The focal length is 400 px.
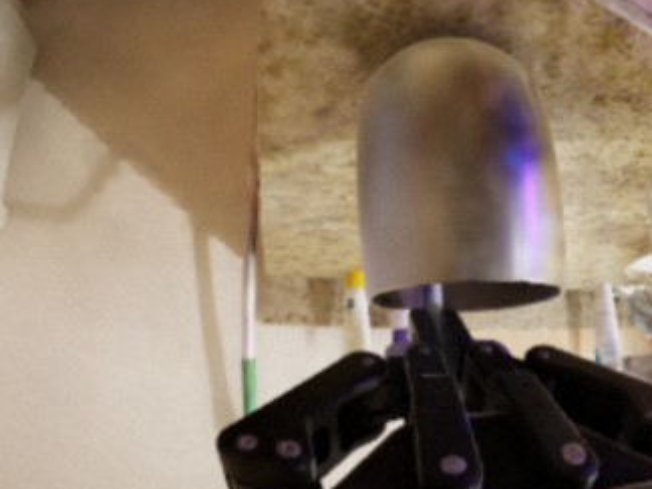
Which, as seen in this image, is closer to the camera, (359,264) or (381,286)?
(381,286)

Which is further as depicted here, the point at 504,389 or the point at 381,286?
the point at 381,286

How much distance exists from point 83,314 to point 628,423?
701 mm

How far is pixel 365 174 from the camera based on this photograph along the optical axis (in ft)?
0.48

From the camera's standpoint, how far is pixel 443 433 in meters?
0.07

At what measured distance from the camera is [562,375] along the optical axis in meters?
0.10

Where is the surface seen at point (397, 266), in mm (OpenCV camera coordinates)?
(22, 7, 126)

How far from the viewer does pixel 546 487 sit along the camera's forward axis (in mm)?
61

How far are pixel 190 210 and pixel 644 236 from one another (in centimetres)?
66.9

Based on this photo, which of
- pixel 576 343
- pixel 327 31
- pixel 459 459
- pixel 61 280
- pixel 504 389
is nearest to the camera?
pixel 459 459

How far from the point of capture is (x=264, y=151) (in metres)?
0.26

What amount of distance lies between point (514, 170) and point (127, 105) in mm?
775

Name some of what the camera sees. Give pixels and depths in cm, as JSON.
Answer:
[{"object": "long pole", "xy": [250, 405], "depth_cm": 53.2}, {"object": "silver container", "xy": [490, 246], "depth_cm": 11.2}, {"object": "white tube", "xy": [610, 337], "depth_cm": 60.6}]

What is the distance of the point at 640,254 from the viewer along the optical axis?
44.3 centimetres

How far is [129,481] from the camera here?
0.52 m

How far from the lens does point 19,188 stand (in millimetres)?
623

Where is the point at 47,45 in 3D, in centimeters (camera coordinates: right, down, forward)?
(-66.3, -47.5, 71.9)

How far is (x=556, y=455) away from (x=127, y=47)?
0.95m
